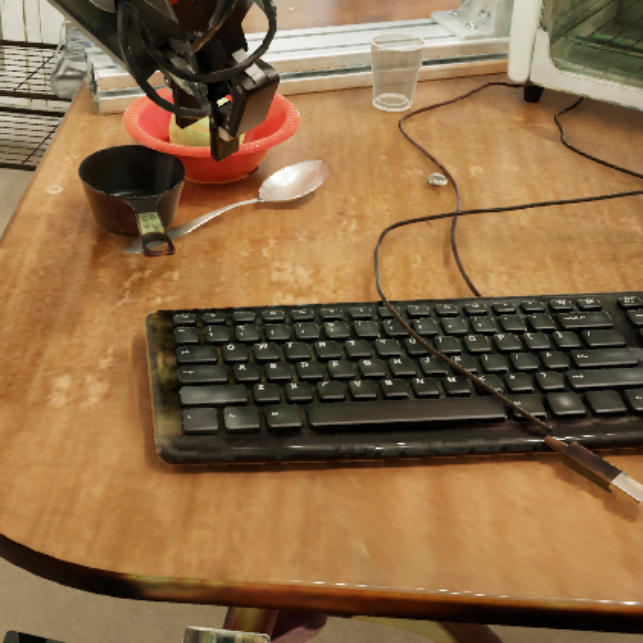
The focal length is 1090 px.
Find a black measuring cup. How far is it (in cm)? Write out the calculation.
Position in the image: (156, 177)
Opposite edges: (84, 193), (176, 204)
Span in pixels = √((176 − 84)² + (204 − 193)²) = 93 px
Actual span ≈ 7.1 cm
Distance = focal length × actual span ÷ span in pixels = 1090 × 7.1 ÷ 93 = 83.2 cm
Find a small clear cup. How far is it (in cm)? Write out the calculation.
Position in the image: (387, 72)
Opposite edges: (398, 32), (398, 111)
Span in pixels = 111 − 32 = 79 px
Actual span ≈ 7.7 cm
Distance = focal length × actual span ÷ span in pixels = 1090 × 7.7 ÷ 79 = 106.2 cm
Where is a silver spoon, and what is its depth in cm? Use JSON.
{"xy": [277, 188], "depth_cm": 90.2}
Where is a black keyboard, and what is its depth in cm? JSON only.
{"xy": [613, 370], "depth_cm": 65.8}
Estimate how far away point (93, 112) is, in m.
1.050
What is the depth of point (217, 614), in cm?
151.1
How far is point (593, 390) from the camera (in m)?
0.649
